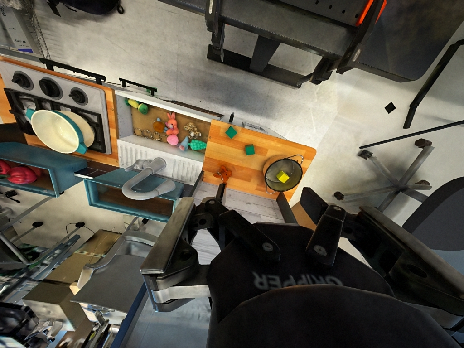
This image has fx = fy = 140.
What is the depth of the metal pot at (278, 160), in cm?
46.7
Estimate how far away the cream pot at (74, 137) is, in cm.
43.0
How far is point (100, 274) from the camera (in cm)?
75.0
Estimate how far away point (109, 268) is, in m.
0.782
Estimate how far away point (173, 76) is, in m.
0.887
